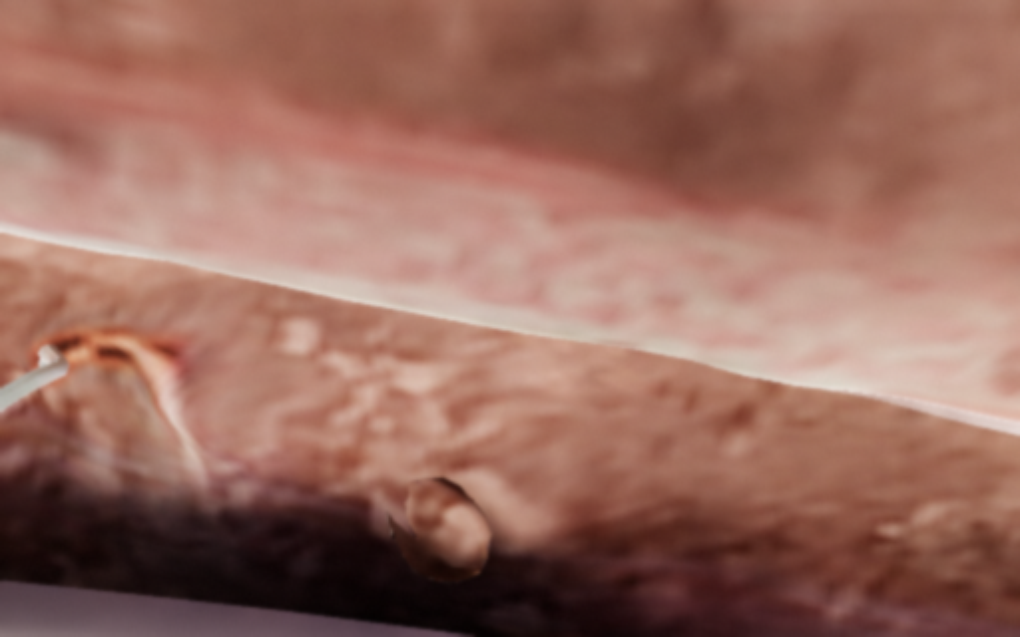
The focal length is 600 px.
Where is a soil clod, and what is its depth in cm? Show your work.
Pixel: (463, 540)
Edge pixels: (412, 482), (469, 577)
Apparent size = √((469 − 412)² + (577 − 482)²) = 111 px
Physical size ≈ 2.8 cm
Depth = focal length × physical size / apparent size = 600 × 2.8 / 111 = 15.1 cm
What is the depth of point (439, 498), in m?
0.14
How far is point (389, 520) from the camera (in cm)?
14.7
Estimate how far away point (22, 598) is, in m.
0.12
